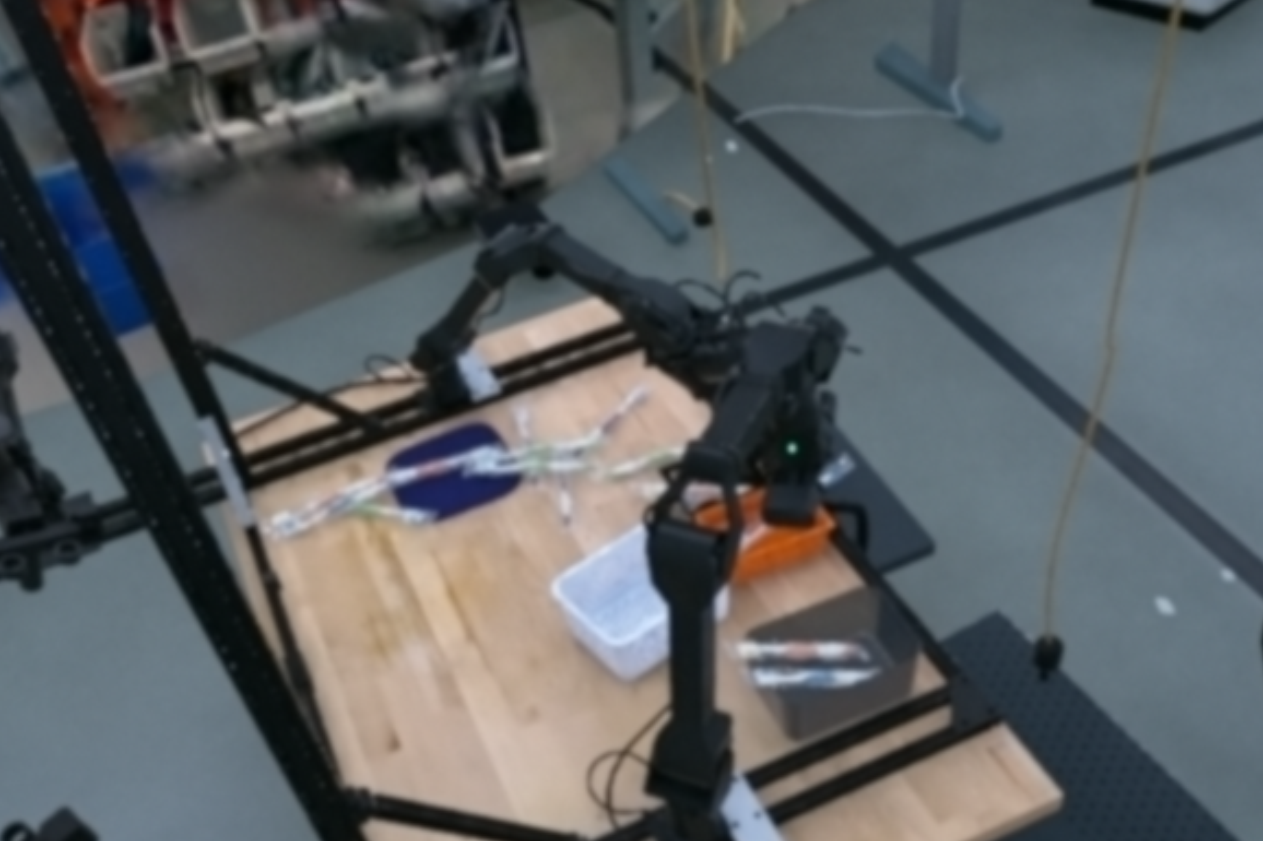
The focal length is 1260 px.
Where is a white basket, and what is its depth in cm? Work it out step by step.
Position in the image: (621, 649)
Endpoints: (592, 555), (658, 661)
Apparent size = √((658 − 592)² + (661 − 555)²) = 125 px
True size ≈ 16.5 cm
Distance from the camera = focal length × true size / apparent size = 1260 × 16.5 / 125 = 166.3 cm
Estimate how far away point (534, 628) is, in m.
1.69
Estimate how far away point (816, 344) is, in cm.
126.7
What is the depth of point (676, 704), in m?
1.30
